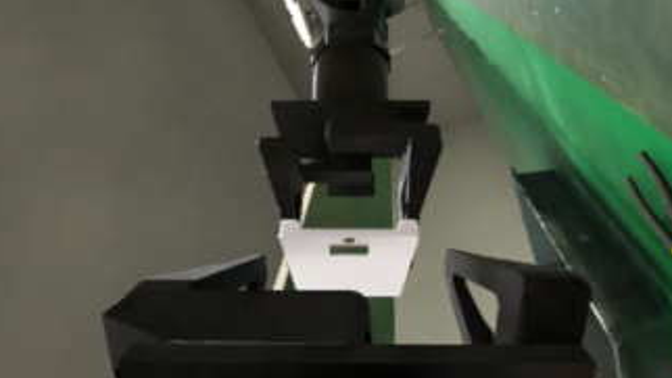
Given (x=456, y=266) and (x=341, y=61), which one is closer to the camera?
(x=456, y=266)

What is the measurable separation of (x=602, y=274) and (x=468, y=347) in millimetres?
637

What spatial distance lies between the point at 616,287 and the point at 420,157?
0.525m

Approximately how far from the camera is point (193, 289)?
11.2 centimetres

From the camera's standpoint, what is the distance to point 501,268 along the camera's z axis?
0.389 ft

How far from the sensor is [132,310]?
0.340 ft

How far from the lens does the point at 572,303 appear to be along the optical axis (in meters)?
0.106

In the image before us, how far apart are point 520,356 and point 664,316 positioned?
0.599 m

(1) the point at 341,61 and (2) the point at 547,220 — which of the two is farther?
(2) the point at 547,220

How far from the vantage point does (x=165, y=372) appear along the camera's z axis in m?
0.083

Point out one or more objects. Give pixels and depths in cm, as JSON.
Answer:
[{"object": "white plastic casing", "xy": [332, 270], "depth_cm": 21.2}, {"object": "black handled pliers", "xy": [664, 189], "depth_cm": 36.2}]

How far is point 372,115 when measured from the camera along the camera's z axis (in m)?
0.237

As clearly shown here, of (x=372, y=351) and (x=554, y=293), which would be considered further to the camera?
(x=554, y=293)

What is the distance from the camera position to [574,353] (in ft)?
0.264

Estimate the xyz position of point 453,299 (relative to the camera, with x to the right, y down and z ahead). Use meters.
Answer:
(0.054, 0.050, 0.168)

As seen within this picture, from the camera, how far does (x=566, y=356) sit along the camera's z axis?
80mm

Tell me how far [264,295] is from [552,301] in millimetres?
83

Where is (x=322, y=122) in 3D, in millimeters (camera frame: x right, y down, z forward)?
(-9, -45, 252)
